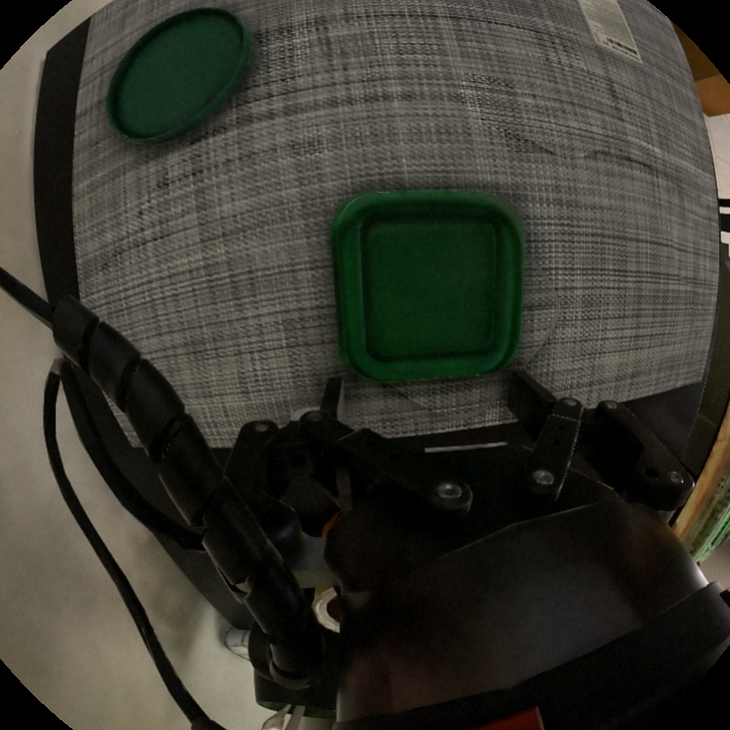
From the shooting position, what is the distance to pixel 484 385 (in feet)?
0.525

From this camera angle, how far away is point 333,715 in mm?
161

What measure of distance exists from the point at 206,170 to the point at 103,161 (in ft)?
0.250

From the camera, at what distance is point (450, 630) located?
0.028 meters

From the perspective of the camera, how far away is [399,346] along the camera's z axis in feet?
0.484

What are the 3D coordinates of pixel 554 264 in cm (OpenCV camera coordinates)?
(9.6, -5.1, 13.6)

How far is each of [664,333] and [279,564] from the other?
0.795 feet

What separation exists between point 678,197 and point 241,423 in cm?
31.1

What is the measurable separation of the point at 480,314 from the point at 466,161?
0.238 ft

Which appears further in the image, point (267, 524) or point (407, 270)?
point (407, 270)

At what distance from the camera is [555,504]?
66mm

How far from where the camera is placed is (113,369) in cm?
4.7

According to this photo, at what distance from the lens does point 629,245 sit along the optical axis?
0.426 feet

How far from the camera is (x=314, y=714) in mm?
163

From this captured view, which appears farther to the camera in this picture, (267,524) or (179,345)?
(179,345)

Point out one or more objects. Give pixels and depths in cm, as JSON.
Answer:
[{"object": "green square lid", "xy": [422, 301], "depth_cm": 14.0}, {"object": "green round lid", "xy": [204, 39], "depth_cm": 8.8}, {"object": "fork", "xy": [281, 713], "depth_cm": 15.2}]

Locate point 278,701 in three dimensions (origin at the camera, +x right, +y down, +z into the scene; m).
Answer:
(-0.061, 0.245, 0.133)

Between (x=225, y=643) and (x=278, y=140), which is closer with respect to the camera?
(x=278, y=140)
